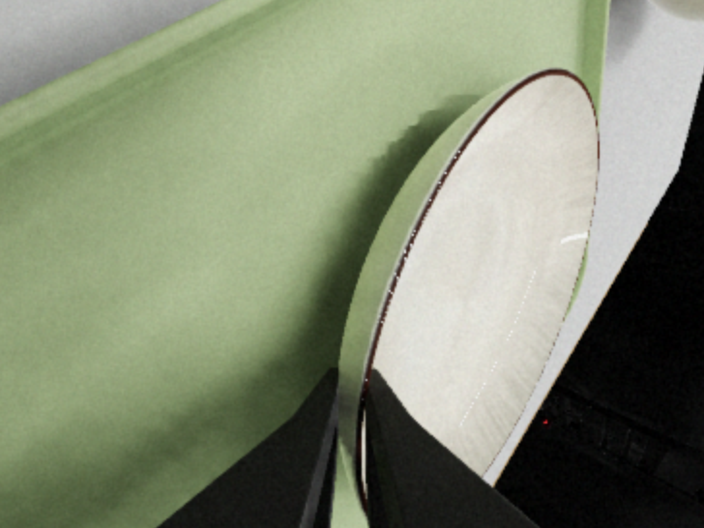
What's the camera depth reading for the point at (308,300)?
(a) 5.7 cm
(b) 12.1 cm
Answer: b
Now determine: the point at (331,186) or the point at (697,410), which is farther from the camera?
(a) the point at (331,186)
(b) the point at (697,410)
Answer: b
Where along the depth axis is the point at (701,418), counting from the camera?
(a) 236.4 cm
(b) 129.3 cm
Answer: b
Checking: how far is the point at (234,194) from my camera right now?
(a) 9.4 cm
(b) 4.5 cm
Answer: a
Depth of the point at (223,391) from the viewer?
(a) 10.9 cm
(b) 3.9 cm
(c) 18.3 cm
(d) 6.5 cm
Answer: a
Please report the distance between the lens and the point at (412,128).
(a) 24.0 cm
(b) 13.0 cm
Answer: b
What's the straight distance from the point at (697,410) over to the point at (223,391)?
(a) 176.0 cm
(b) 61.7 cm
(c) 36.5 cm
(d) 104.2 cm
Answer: a
